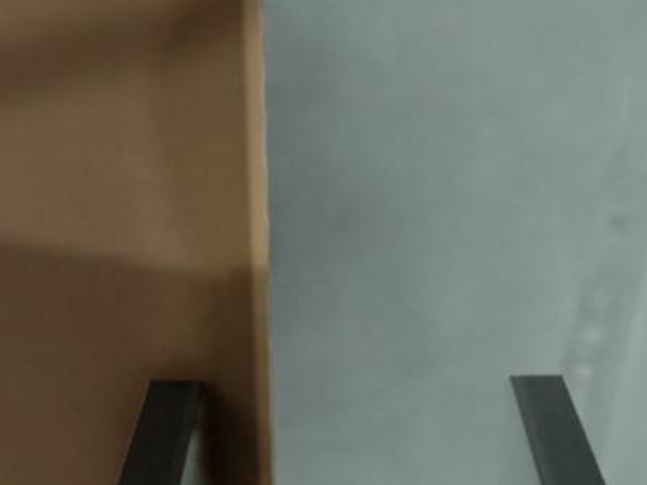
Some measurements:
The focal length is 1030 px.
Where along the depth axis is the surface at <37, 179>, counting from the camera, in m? 0.117 m
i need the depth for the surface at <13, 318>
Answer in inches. 4.9 in
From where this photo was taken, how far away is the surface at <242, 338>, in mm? 122 mm
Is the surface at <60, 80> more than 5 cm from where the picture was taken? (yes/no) Yes
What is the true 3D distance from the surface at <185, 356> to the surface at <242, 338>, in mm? 8 mm
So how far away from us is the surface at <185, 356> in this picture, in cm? 12.4 cm
